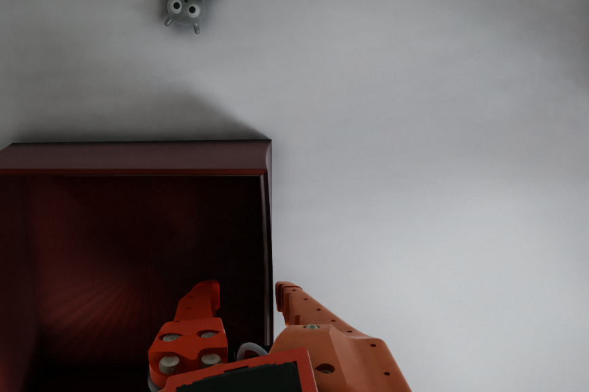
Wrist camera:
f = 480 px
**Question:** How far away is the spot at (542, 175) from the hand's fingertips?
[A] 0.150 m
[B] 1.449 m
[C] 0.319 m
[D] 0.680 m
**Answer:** [A]

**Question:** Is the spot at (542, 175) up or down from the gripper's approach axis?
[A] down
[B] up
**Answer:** [B]

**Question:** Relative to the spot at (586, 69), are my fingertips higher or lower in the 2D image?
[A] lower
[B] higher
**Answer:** [A]

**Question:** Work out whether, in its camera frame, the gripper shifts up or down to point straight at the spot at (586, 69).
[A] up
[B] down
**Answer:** [A]

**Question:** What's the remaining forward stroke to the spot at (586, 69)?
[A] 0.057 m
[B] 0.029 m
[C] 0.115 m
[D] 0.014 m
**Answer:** [B]

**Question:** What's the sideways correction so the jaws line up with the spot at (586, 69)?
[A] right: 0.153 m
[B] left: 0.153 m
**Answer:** [A]

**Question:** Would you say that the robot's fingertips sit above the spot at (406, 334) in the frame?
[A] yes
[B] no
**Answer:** [A]

